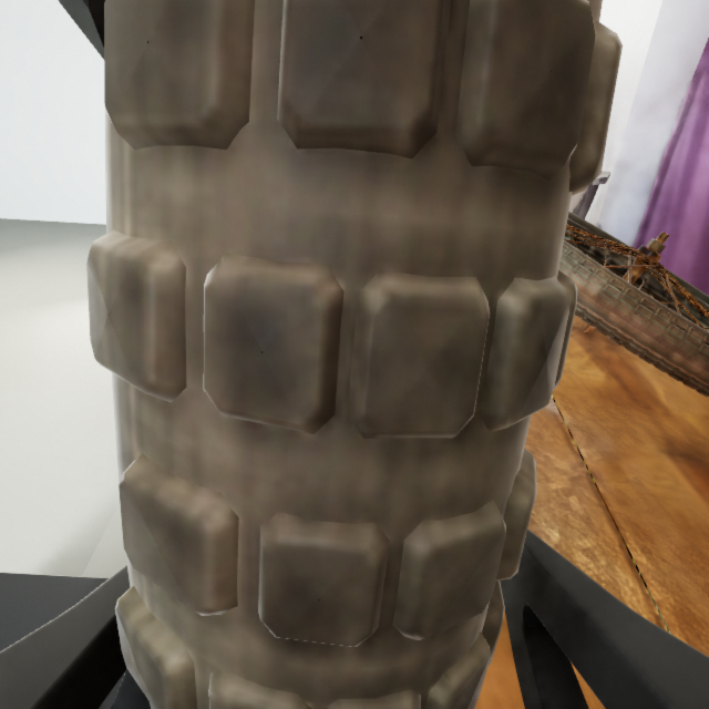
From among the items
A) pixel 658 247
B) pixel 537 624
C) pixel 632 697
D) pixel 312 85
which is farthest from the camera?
pixel 658 247

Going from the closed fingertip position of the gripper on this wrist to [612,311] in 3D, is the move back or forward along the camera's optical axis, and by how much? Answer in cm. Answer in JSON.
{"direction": "forward", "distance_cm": 35.9}

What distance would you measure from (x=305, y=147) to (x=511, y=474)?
0.04 m

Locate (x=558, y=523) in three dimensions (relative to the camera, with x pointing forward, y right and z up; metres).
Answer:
(0.437, 0.165, -0.136)

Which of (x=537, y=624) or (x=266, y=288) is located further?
(x=537, y=624)

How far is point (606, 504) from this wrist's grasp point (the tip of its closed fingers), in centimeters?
41.7

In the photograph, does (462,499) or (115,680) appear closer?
(462,499)

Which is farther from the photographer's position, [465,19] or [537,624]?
[537,624]

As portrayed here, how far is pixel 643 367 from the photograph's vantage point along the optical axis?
654 millimetres

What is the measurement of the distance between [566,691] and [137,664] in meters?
0.07

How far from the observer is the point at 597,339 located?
27.87 inches

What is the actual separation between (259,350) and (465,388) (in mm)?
16

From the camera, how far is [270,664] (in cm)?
5.2

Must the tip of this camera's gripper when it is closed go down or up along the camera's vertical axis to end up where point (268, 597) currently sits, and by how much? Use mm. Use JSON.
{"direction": "up", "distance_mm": 18}

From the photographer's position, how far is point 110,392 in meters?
1.75

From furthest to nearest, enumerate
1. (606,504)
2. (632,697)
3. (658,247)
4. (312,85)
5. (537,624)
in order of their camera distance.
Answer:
(658,247), (606,504), (537,624), (632,697), (312,85)

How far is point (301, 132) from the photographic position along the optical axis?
0.04 m

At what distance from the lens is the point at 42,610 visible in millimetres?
850

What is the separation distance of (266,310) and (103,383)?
6.362 feet

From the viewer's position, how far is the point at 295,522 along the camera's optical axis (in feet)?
0.15

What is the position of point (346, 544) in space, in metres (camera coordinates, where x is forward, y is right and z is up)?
(0.044, -0.001, -0.016)

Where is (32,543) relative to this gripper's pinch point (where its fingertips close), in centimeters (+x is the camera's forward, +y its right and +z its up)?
(113.8, -73.9, -39.5)

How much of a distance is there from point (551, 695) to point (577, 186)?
0.08m

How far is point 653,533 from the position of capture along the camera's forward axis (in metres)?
0.43

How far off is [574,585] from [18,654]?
74 mm

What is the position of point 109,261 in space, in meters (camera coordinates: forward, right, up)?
(0.046, -0.021, 0.008)

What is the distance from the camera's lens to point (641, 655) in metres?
0.06
